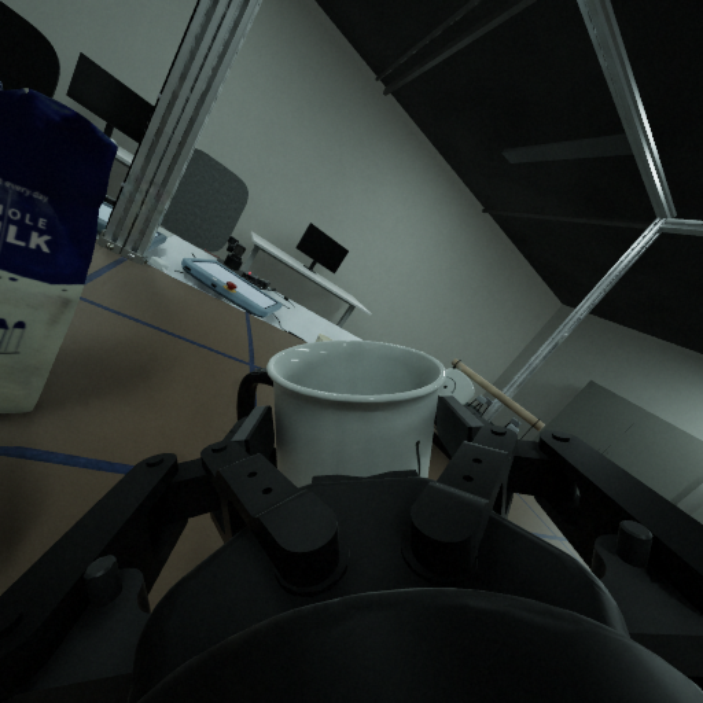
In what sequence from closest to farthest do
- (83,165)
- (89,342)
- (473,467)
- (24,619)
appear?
(24,619), (473,467), (83,165), (89,342)

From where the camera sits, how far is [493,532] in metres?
0.063

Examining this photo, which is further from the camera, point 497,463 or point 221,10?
point 221,10

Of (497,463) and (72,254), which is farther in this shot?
(72,254)

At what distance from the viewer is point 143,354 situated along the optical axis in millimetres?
342

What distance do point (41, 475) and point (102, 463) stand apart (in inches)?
1.25

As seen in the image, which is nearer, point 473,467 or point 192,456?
point 473,467

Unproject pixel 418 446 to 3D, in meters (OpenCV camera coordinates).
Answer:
(0.029, 0.042, 0.127)

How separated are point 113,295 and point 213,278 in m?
0.485

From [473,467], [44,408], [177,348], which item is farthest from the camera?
[177,348]

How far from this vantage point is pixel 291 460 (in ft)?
0.427

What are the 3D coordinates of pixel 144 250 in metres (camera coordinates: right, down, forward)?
(-0.385, -0.188, 0.540)

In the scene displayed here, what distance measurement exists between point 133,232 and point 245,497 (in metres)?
0.635

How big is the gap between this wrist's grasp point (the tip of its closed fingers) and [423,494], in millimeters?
91

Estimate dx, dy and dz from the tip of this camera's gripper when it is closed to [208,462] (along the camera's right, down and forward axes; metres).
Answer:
(-0.048, 0.002, -0.060)

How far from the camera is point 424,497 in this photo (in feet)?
0.202

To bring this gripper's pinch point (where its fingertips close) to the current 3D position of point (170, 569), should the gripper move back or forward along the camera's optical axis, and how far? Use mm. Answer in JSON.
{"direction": "forward", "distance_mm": 34}

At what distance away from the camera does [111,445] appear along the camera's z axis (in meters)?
0.230

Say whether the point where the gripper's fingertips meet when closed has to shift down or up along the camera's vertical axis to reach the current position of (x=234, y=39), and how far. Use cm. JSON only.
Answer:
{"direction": "up", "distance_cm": 51.9}

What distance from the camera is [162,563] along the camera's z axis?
8.3 cm

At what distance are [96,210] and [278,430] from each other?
17.9 cm

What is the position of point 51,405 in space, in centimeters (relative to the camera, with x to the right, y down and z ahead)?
(-23.7, 4.3, 22.8)

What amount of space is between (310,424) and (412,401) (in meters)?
0.042

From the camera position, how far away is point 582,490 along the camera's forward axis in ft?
0.259

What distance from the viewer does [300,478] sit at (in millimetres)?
129

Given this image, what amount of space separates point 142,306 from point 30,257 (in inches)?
11.34

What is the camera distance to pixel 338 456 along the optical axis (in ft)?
0.385
